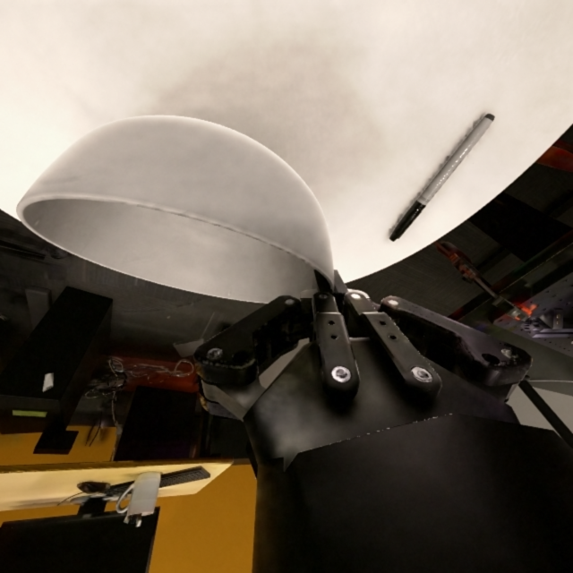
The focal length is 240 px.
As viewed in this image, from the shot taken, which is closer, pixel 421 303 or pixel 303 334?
pixel 303 334

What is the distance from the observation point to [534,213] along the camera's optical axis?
1.454 ft

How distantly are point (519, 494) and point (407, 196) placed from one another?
0.936 feet

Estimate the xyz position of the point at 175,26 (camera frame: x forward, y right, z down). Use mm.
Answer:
(159, -73, -171)

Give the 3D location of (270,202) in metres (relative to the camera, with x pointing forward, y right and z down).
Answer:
(0.095, -0.006, -0.033)

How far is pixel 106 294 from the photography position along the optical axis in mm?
1236

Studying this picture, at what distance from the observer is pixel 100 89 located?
0.577 feet

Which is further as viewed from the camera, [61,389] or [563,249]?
[61,389]

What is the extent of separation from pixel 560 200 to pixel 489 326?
1241 millimetres

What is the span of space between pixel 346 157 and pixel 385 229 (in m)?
0.105

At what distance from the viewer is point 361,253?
315 mm

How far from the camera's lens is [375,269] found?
33.8cm

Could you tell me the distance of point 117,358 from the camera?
63.98 inches

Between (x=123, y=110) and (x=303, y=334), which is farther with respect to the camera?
(x=123, y=110)

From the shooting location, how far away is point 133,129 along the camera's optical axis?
9.1 cm

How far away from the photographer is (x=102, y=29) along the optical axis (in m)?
0.156

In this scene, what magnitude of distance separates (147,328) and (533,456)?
66.10 inches
